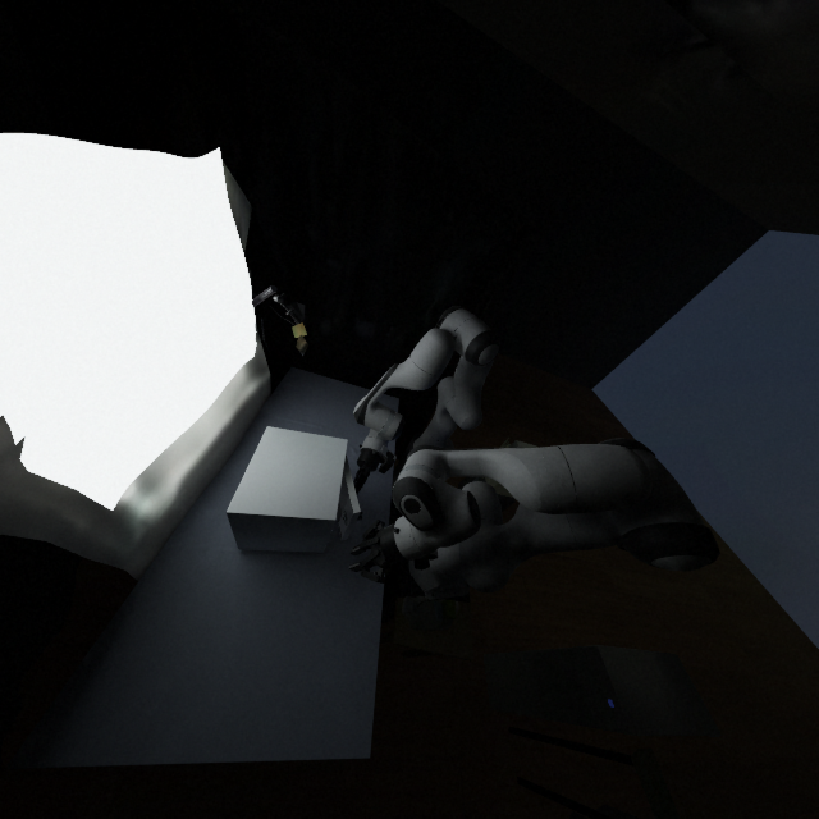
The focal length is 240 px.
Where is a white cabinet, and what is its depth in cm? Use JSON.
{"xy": [306, 500], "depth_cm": 58.6}
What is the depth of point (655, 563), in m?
0.359
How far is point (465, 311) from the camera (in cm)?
69.9
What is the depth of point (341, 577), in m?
0.709
